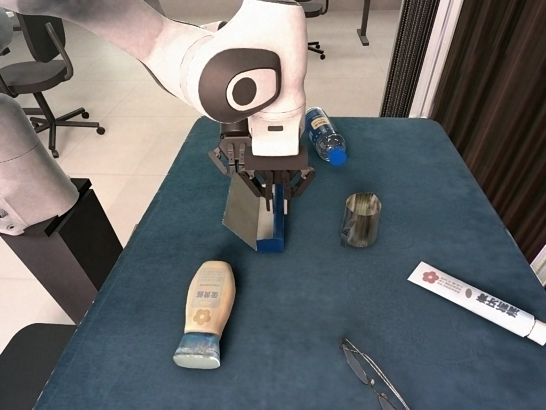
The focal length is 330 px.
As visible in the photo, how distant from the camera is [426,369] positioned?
432 millimetres

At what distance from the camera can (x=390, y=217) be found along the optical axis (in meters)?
0.652

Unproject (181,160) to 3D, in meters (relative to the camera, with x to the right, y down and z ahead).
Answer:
(-0.236, -0.114, 0.835)

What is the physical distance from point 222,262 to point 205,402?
19.2 cm

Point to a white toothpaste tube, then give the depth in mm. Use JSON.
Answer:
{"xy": [445, 287], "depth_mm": 511}

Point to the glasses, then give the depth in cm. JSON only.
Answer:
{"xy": [382, 401], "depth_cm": 37.6}

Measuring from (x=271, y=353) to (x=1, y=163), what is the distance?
568 mm

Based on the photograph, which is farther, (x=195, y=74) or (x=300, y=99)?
(x=300, y=99)

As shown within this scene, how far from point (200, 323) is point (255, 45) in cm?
36.1

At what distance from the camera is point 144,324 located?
496 mm

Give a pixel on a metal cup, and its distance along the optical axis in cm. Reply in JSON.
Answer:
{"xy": [359, 222], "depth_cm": 55.7}

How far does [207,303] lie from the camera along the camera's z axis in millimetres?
468

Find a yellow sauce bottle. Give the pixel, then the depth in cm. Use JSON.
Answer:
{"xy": [214, 292], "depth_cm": 48.2}

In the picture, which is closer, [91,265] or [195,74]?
[195,74]

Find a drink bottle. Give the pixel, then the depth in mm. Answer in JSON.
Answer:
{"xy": [322, 142], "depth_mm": 768}

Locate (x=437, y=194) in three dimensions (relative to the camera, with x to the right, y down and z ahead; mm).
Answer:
(352, -22, 698)

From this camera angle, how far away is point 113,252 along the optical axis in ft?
2.806

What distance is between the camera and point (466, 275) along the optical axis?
54.2cm

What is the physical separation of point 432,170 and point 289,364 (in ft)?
1.844

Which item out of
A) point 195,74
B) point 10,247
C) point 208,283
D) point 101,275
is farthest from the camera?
point 101,275

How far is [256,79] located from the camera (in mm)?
376

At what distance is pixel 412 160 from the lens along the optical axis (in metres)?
0.796
